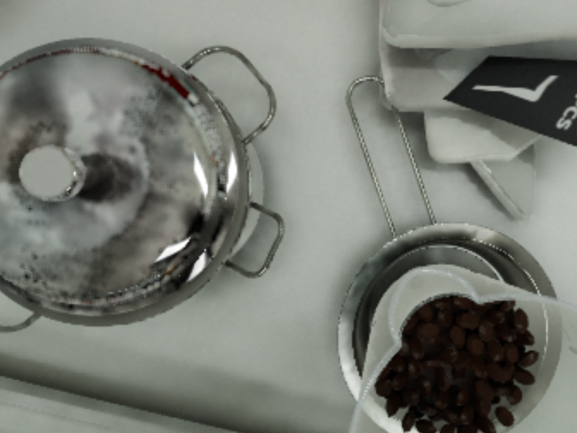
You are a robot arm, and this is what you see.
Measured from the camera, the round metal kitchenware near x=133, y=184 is 12.7 centimeters away.
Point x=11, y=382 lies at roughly 20.1 centimeters from the camera.
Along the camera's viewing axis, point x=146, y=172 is 12.5 centimeters out.
